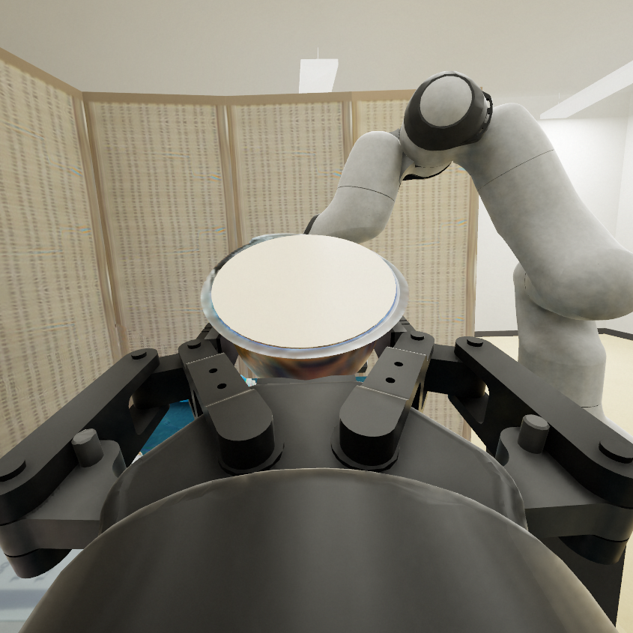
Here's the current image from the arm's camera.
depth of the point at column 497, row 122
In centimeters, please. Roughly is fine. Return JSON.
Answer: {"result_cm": 44}
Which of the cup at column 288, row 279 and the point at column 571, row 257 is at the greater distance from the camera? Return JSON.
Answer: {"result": "point at column 571, row 257"}
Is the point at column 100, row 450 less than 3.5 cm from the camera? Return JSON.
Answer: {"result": false}
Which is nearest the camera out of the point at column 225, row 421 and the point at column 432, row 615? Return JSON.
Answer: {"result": "point at column 432, row 615"}
